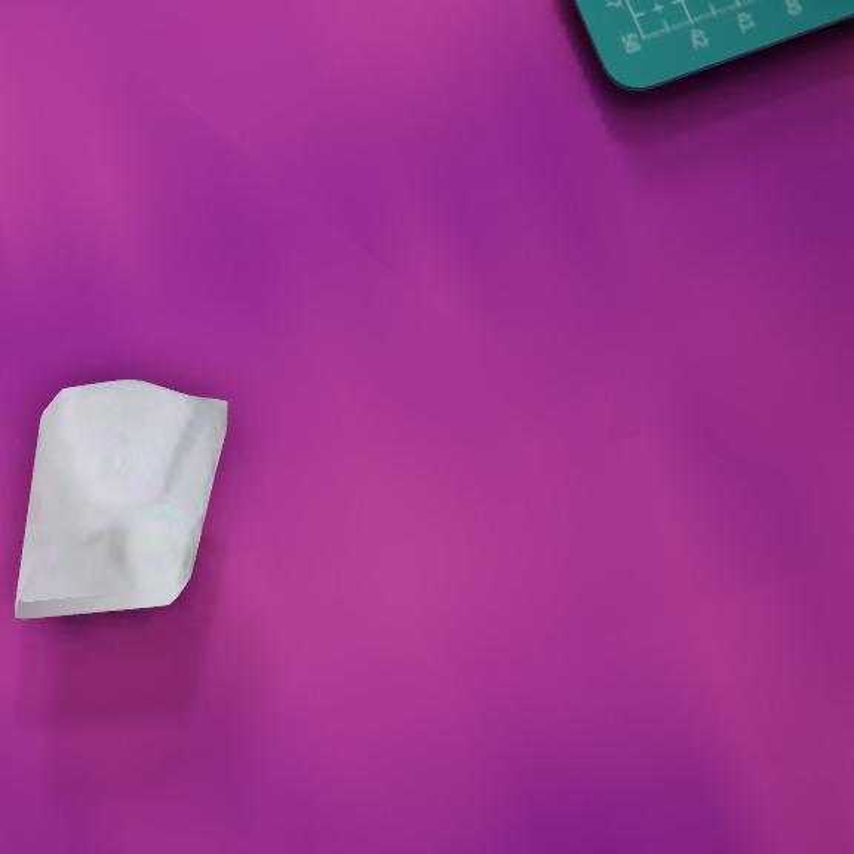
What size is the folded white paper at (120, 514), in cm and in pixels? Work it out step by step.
Physical span: about 4.3 cm
Edge pixels: (107, 610), (139, 381)
Span in pixels = sqrt((139 - 107)^2 + (610 - 381)^2) = 231 px
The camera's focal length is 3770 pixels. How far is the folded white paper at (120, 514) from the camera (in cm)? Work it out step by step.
Depth = focal length * physical span / span in pixels = 3770 * 4.3 / 231 = 70.2 cm
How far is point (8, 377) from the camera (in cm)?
72.2
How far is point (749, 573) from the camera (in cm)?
71.1
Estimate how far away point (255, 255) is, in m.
0.729
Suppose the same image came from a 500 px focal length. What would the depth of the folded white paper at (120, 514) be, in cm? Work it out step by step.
Depth = focal length * physical span / span in pixels = 500 * 4.3 / 231 = 9.3 cm
